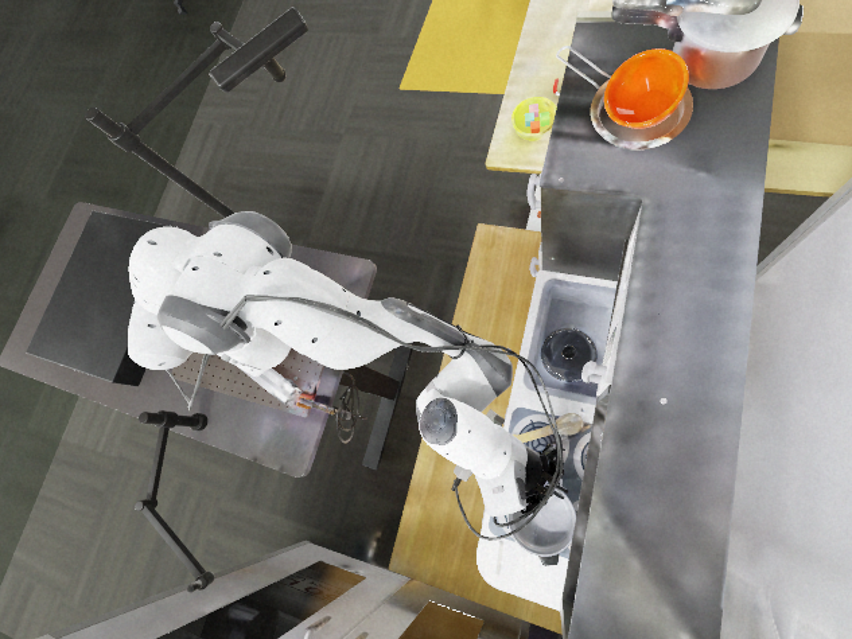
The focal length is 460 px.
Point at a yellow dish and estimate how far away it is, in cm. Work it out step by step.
Position in the image: (547, 106)
Endpoints: (533, 96), (533, 141)
Span in the image = 141 - 96 = 45 px
Physical span ≈ 13.5 cm
Distance from the camera = focal length * physical span / span in the image = 460 * 13.5 / 45 = 138.0 cm
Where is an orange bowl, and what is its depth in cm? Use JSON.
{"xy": [661, 71], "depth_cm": 64.0}
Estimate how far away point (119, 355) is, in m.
1.286
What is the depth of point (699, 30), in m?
0.590
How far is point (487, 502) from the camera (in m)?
0.706
